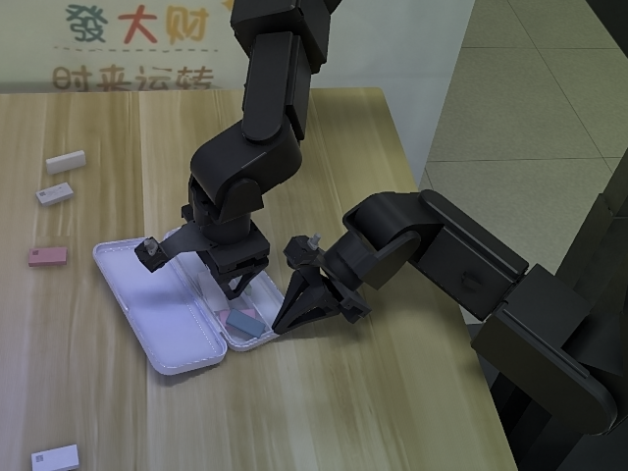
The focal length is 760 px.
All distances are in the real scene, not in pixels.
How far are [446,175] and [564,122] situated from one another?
1.756 ft

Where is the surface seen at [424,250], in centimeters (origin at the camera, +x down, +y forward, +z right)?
(1.8, 90.3, 13.0)

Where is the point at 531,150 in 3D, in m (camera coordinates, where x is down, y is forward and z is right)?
(-0.267, 2.402, 0.683)

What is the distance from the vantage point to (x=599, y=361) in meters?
0.790

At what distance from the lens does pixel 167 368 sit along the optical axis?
2.707 feet

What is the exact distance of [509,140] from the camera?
242.2 cm

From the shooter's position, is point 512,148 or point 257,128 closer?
point 257,128

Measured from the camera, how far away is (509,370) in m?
0.849

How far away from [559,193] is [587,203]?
8.4 centimetres

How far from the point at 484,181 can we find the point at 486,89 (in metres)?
0.467

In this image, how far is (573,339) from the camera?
836mm

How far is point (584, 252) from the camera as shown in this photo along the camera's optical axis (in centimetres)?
102.3

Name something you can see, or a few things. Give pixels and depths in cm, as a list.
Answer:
- pink eraser (54, 255): 94.7 cm
- white eraser (48, 197): 101.0 cm
- blue eraser (239, 318): 89.0 cm

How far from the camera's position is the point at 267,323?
0.904 metres

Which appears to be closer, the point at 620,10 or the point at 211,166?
the point at 620,10

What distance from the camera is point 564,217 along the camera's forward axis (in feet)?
7.255

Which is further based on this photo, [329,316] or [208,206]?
[329,316]

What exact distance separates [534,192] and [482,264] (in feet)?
4.907
